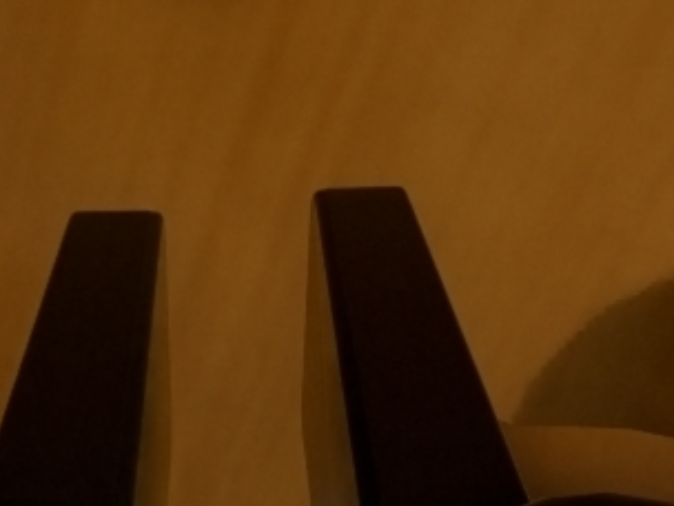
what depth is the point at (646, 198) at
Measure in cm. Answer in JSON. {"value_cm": 13.8}
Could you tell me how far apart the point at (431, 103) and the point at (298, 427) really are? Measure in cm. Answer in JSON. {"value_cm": 5.3}
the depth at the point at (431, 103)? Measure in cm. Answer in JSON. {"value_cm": 12.8}
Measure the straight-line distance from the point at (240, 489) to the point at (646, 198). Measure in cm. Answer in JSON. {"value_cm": 7.3}
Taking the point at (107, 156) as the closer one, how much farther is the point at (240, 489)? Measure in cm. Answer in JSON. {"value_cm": 2.7}
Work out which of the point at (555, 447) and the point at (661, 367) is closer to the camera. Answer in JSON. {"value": "point at (555, 447)"}
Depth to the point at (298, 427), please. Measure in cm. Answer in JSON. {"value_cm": 14.8}
